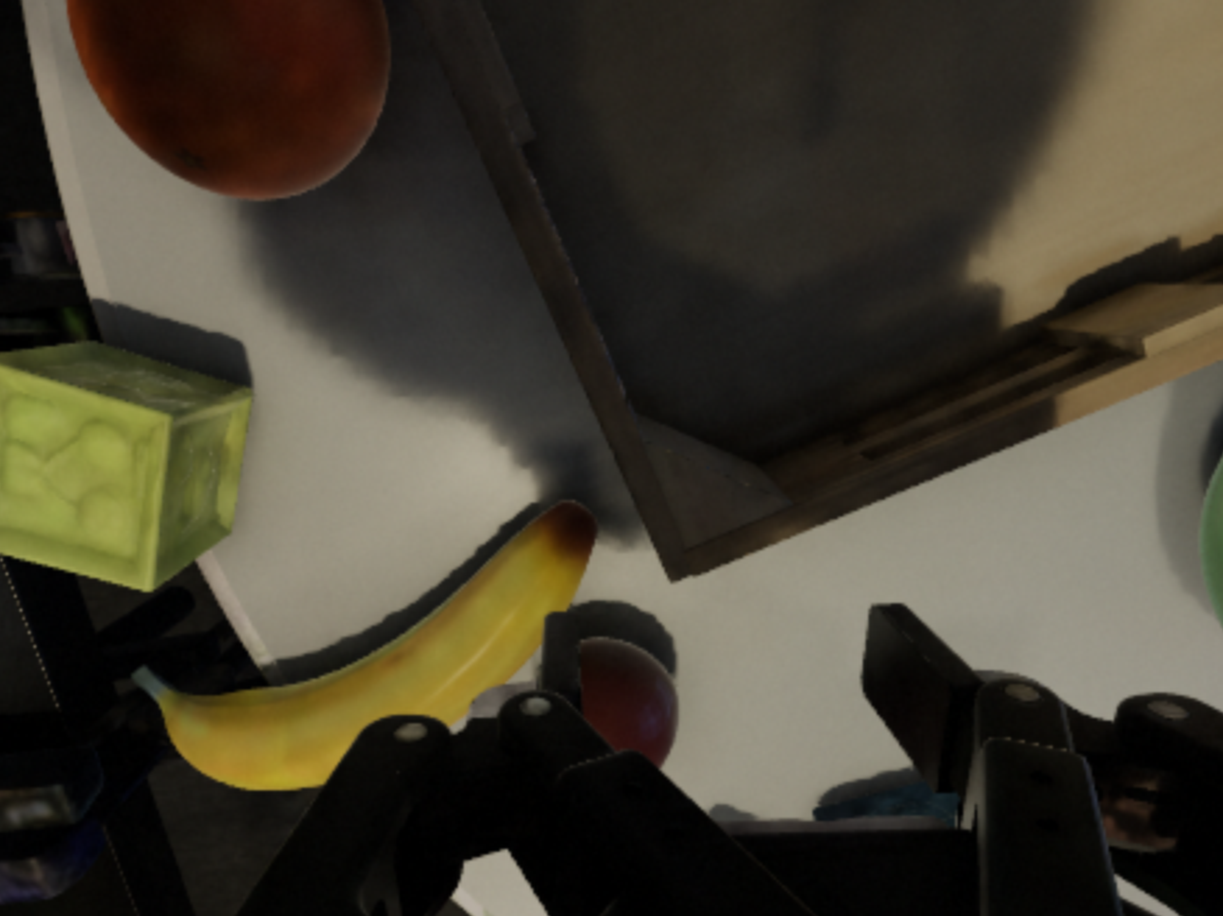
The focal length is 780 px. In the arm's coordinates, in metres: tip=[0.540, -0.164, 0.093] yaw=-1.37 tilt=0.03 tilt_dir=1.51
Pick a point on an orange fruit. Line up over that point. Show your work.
Orange fruit: at (247, 99)
Spot straight below the gripper: (690, 565)
Gap right in the image ≈ -0.100 m
Gap up in the image ≈ 0.115 m
Image right, in the arm's axes = (cos(yaw), sin(yaw)) = (cos(-1.37), sin(-1.37)) = (0.199, -0.980)
Image up, in the arm's axes = (-sin(yaw), cos(yaw)) = (0.980, 0.199)
Move = gap right × image right + gap up × image up = -0.100 × (0.199, -0.980) + 0.115 × (0.980, 0.199) = (0.093, 0.121) m
New position = tip + move = (0.540, -0.164) + (0.093, 0.121) = (0.633, -0.043) m
Distance to move = √(0.093² + 0.121²) = 0.153 m
Lined up to begin with (within 0.02 m)? 0.153 ≥ 0.02, so no
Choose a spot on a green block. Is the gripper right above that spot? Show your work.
Green block: at (146, 437)
Spot straight below the gripper: (690, 565)
Gap right in the image ≈ -0.147 m
Gap up in the image ≈ 0.039 m
Image right, in the arm's axes = (cos(yaw), sin(yaw)) = (cos(-1.37), sin(-1.37)) = (0.199, -0.980)
Image up, in the arm's axes = (-sin(yaw), cos(yaw)) = (0.980, 0.199)
Move = gap right × image right + gap up × image up = -0.147 × (0.199, -0.980) + 0.039 × (0.980, 0.199) = (0.009, 0.152) m
New position = tip + move = (0.540, -0.164) + (0.009, 0.152) = (0.549, -0.012) m
Distance to move = √(0.009² + 0.152²) = 0.152 m
Lined up (within 0.02 m)? 0.152 ≥ 0.02, so no
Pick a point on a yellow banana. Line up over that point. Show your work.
Yellow banana: at (227, 727)
Spot straight below the gripper: (690, 565)
Gap right in the image ≈ -0.153 m
Gap up in the image ≈ -0.065 m
Image right, in the arm's axes = (cos(yaw), sin(yaw)) = (cos(-1.37), sin(-1.37)) = (0.199, -0.980)
Image up, in the arm's axes = (-sin(yaw), cos(yaw)) = (0.980, 0.199)
Move = gap right × image right + gap up × image up = -0.153 × (0.199, -0.980) + (-0.065) × (0.980, 0.199) = (-0.094, 0.137) m
New position = tip + move = (0.540, -0.164) + (-0.094, 0.137) = (0.446, -0.027) m
Distance to move = √((-0.094)² + 0.137²) = 0.166 m
Lined up to begin with (within 0.02 m)? 0.166 ≥ 0.02, so no
